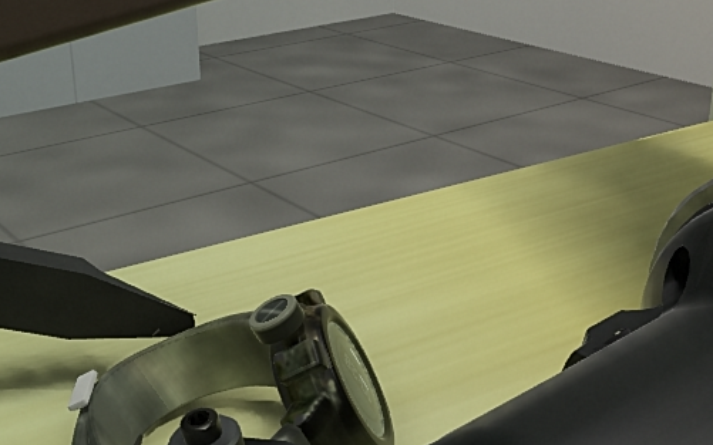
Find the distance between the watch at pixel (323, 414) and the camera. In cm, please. Roughly 23.5 centimeters.
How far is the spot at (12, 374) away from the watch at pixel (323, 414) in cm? Roughly 12.0 centimeters.
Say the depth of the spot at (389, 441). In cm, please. Roughly 25.8 centimeters.
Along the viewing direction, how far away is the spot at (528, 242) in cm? Roughly 39.8 centimeters.
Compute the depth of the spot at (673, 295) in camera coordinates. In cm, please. Roughly 15.7 centimeters.
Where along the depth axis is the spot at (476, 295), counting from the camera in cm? Roughly 35.8 centimeters.
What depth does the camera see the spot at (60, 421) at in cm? Roughly 28.6 centimeters.
